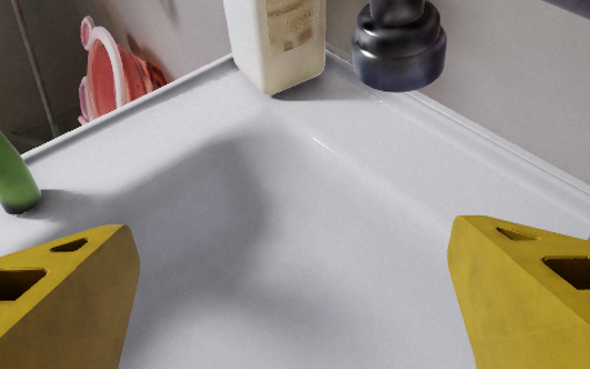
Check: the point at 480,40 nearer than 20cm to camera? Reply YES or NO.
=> NO
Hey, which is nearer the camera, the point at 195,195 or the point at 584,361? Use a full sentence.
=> Comparing the point at 195,195 with the point at 584,361, the nearer to the camera is the point at 584,361.
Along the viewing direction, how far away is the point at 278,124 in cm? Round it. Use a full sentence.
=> From the viewpoint of this photo, the point at 278,124 is 44cm away.
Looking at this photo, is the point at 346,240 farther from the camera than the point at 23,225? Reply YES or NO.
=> YES
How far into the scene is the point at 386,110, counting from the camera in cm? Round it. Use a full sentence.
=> The point at 386,110 sits 44cm from the camera.
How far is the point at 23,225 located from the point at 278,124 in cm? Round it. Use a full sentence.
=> The Euclidean distance from the point at 23,225 to the point at 278,124 measures 25cm.
